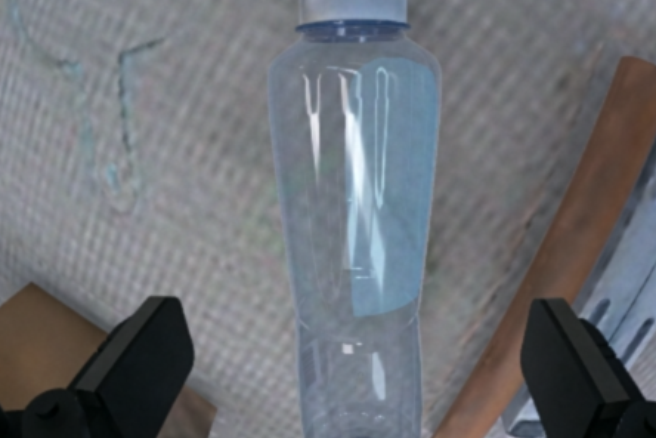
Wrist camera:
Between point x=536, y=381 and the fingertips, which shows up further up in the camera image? the fingertips
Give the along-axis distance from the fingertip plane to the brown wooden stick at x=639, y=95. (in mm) approximately 67 mm
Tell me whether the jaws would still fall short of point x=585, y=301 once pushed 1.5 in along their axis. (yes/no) yes
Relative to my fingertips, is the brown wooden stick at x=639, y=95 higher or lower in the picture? higher
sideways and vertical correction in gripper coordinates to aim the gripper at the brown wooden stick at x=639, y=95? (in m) 0.11 m right, 0.06 m up
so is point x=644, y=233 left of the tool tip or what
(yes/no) no
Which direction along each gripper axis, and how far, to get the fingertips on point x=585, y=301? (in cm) 11 cm right, 5 cm down, 8 cm forward
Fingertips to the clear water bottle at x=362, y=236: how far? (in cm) approximately 3 cm
